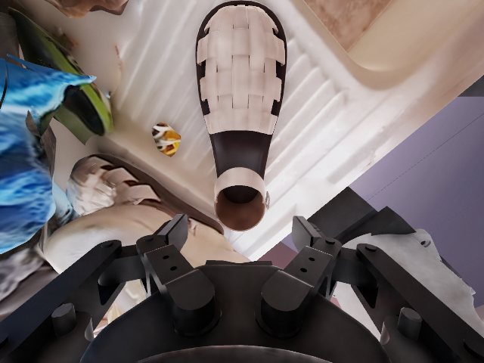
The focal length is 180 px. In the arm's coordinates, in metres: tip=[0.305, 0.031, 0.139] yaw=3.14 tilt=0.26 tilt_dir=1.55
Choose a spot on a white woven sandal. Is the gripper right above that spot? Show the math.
White woven sandal: pixel (237, 106)
Where the gripper would land: (241, 173)
Error right in the picture ≈ -0.004 m
Error up in the picture ≈ 0.089 m
Picture right, in the arm's axes = (cos(yaw), sin(yaw)) = (cos(3.14), sin(3.14)) = (-1.000, 0.002)
Picture up, in the arm's axes = (-sin(yaw), cos(yaw)) = (-0.002, -1.000)
Move = error right · picture right + error up · picture up = -0.004 · (-1.000, 0.002) + 0.089 · (-0.002, -1.000) = (0.004, -0.089) m
New position = tip + move = (0.305, 0.031) + (0.004, -0.089) = (0.309, -0.058) m
Distance to move = √(0.004² + (-0.089)²) = 0.089 m
Lined up (within 0.02 m)? 0.089 ≥ 0.02, so no
